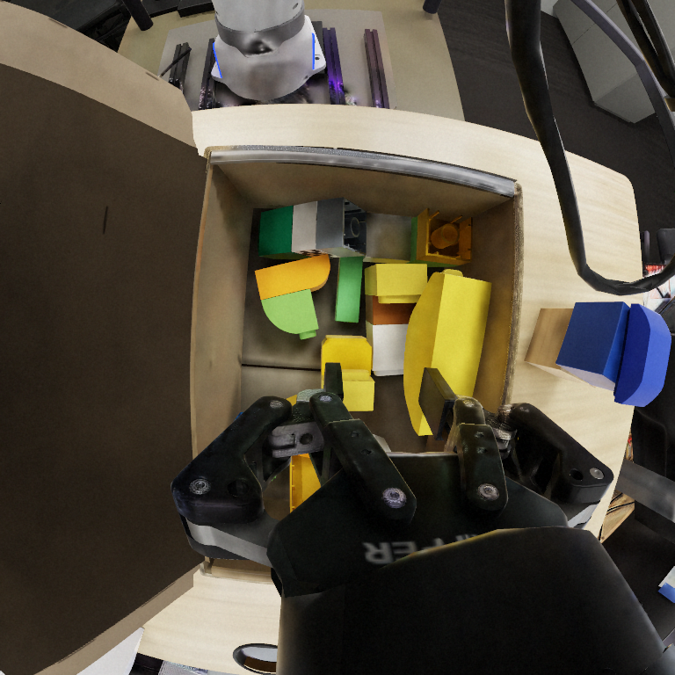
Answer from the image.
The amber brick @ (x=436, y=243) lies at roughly 20.1 centimeters from the camera.
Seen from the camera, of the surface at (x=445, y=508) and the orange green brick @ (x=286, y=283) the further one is the orange green brick @ (x=286, y=283).
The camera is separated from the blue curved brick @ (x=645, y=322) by 13.8 centimeters.
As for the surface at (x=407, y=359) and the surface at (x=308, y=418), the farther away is the surface at (x=407, y=359).
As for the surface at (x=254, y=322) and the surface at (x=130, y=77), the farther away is the surface at (x=254, y=322).
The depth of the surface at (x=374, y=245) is 21.6 centimeters.
